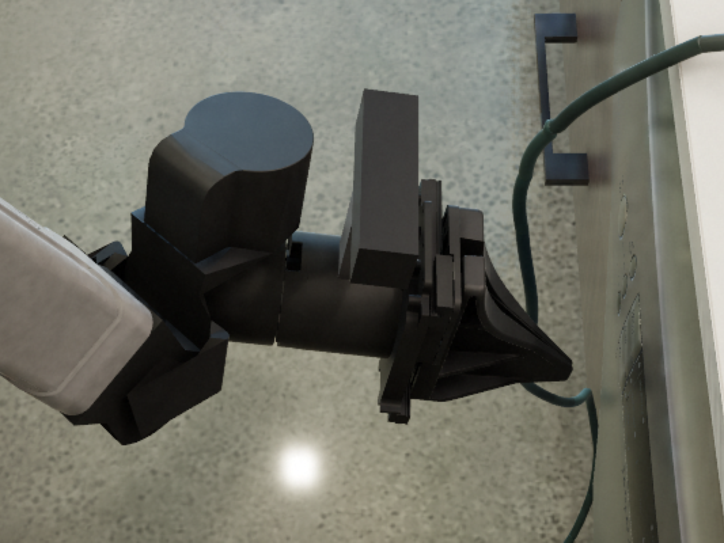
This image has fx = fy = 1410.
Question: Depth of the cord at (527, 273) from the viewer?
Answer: 84.4 centimeters

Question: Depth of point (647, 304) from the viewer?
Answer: 65.6 centimeters

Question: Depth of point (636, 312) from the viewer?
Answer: 67.0 centimeters

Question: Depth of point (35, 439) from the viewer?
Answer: 155.0 centimeters

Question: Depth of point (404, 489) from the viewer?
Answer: 147.9 centimeters

